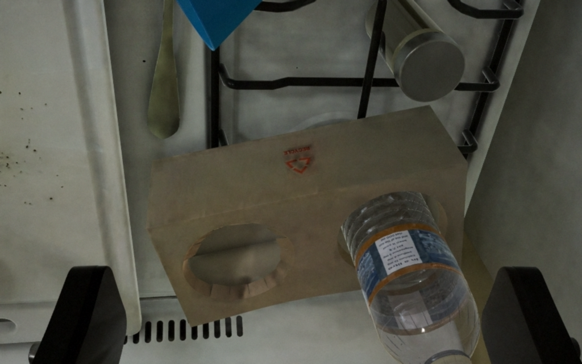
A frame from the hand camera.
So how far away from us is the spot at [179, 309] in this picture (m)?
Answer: 0.533 m
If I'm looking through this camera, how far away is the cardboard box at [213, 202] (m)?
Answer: 0.362 m
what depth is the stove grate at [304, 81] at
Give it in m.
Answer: 0.396 m
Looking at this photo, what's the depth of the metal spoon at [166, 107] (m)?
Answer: 0.409 m
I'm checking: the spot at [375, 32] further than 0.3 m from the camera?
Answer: yes
